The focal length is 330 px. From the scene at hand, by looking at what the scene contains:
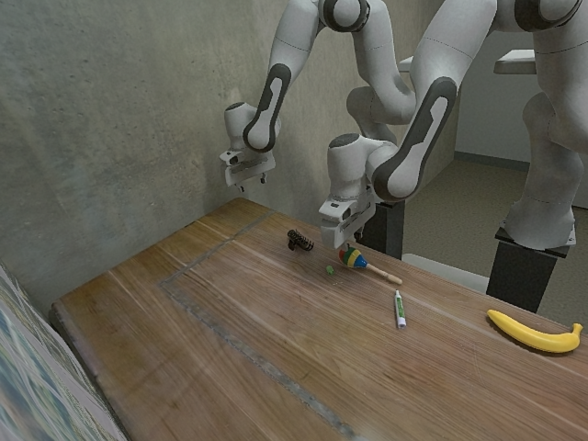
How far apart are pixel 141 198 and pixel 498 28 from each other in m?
1.079

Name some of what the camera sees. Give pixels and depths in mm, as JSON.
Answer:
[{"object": "yellow banana", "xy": [515, 330], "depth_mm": 691}, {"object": "colourful maraca", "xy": [350, 261], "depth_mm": 926}]

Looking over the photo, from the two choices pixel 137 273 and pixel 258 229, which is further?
pixel 258 229

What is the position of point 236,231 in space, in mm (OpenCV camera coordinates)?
(-207, 38, 1197)

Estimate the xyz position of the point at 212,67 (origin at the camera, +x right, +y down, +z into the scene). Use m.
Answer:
(-0.292, -0.548, 1.191)

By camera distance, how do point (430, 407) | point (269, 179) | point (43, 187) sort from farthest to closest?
point (269, 179)
point (43, 187)
point (430, 407)

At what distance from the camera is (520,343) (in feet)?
2.289

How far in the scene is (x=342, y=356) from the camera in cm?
72.7

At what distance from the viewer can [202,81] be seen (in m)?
1.177

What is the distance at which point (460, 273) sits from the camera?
1.560 meters

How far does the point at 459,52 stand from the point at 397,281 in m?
0.536

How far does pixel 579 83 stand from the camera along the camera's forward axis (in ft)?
2.230

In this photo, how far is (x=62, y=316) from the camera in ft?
3.106

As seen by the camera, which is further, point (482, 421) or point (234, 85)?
point (234, 85)

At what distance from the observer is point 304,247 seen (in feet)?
3.366

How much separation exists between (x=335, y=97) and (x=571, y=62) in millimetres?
1171

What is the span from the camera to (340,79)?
1.724 meters

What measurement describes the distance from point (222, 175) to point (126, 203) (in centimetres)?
32.7
